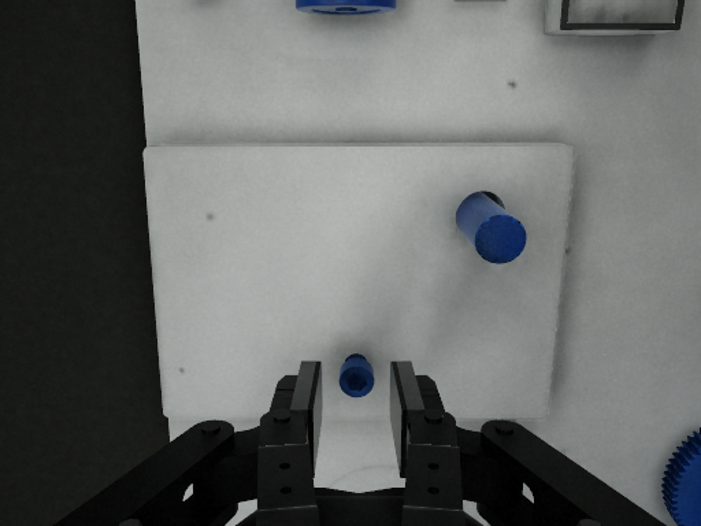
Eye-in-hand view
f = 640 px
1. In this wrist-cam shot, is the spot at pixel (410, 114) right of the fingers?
yes
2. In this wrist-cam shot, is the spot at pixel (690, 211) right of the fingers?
yes
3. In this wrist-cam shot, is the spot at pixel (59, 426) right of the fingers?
no
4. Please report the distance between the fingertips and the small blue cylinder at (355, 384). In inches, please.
1.0 in
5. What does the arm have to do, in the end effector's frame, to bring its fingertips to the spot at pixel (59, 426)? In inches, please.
5.0 in left / 1.7 in down / 2.2 in forward
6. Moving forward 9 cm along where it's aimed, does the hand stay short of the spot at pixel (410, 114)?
no
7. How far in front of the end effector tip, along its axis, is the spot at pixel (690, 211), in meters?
0.046 m
